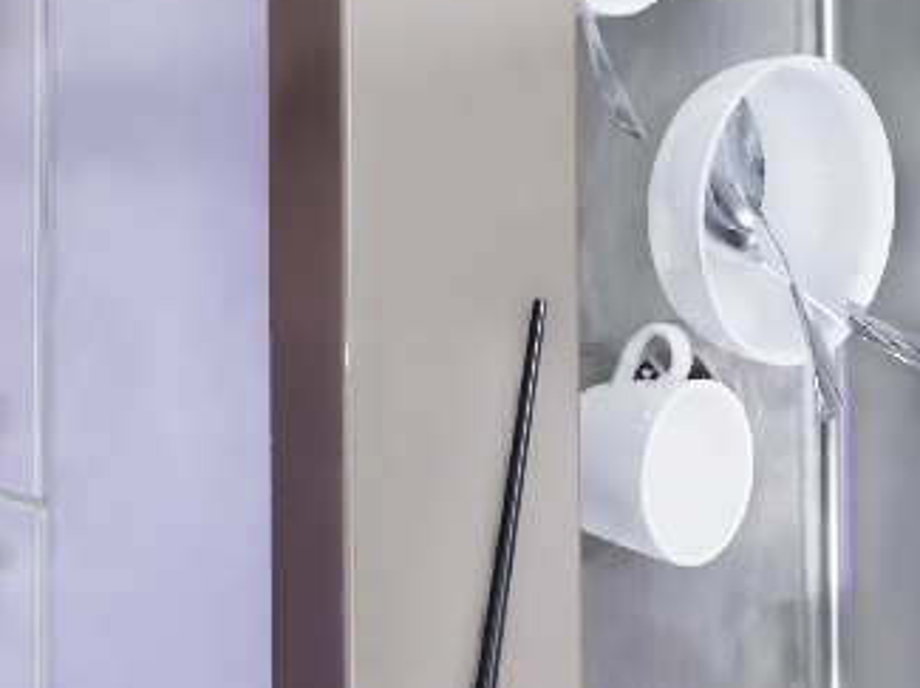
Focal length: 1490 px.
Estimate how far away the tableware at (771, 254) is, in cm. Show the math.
True size ≈ 16.2 cm
Opposite edges: (771, 59), (771, 364)
Size in pixels = 364 - 59 = 305 px
Distance from the camera = focal length * true size / size in pixels = 1490 * 16.2 / 305 = 79.1 cm
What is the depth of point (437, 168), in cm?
45.1
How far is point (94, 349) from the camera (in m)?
0.553
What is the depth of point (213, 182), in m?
0.495
